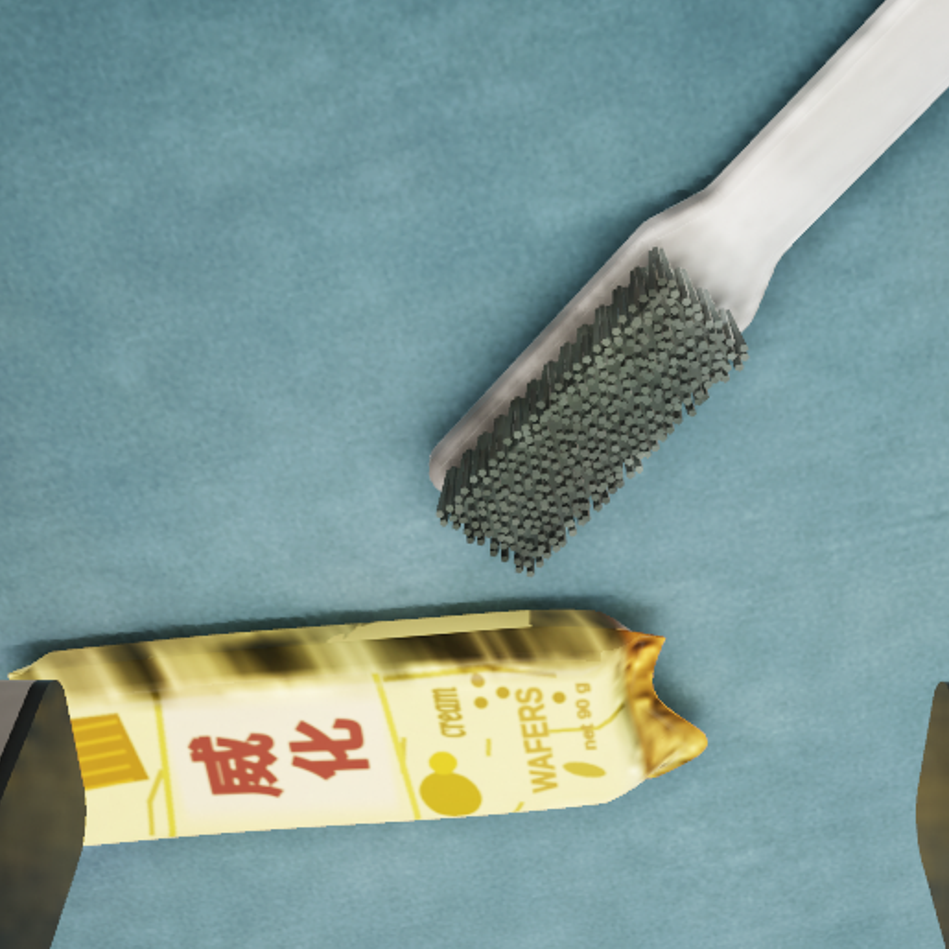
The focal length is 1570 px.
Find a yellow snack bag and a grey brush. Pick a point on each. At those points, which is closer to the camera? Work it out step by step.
Yellow snack bag: at (531, 679), depth ≈ 42.8 cm
Grey brush: at (557, 437), depth ≈ 38.2 cm
Depths: 38.2 < 42.8
Closer to the camera: grey brush
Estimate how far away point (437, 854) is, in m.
0.49
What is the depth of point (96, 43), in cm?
36.6
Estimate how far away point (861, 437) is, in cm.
42.0
